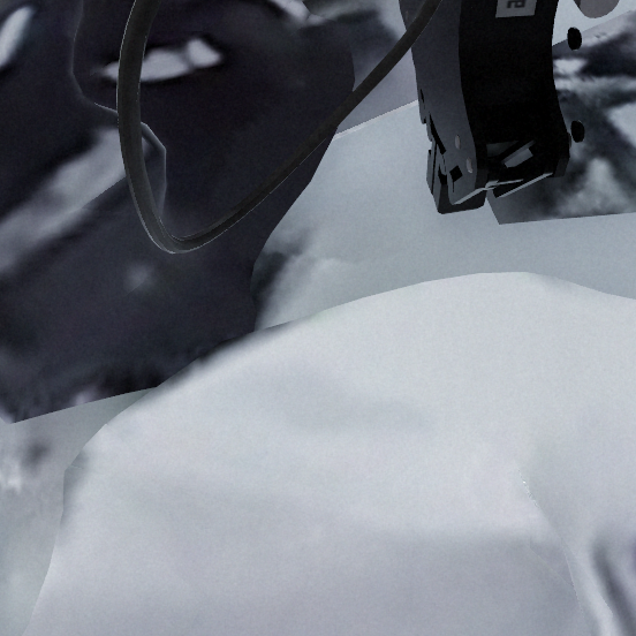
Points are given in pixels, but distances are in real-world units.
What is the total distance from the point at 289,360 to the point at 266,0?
0.197m

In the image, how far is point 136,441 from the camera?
16.3 cm

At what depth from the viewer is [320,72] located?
0.255 meters

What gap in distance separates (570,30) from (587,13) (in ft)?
0.133

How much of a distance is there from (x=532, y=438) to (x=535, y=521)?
0.030 meters

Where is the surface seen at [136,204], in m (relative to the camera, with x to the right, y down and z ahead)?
(-0.028, -0.017, 0.091)

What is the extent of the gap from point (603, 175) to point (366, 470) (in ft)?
0.472

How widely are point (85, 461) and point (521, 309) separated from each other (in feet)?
0.378

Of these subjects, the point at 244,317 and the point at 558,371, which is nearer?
the point at 558,371

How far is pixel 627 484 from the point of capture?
13.5 cm

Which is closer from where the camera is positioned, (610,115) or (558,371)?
(558,371)

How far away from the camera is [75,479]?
13.5 cm

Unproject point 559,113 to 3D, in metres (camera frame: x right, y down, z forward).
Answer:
(0.060, -0.051, 0.139)

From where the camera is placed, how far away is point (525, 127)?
0.495ft

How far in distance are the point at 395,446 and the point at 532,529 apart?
36mm

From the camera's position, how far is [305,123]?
0.806 feet

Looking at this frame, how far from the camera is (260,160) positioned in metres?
0.244

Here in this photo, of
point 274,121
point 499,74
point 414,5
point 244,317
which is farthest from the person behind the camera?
point 274,121

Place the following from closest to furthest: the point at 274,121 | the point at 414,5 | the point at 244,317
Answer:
the point at 414,5
the point at 244,317
the point at 274,121

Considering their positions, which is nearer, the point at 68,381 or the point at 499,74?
the point at 499,74

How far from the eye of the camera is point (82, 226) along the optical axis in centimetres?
17.9

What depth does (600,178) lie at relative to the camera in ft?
0.660

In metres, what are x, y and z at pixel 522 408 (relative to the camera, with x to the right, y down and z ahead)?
(0.048, 0.022, 0.138)
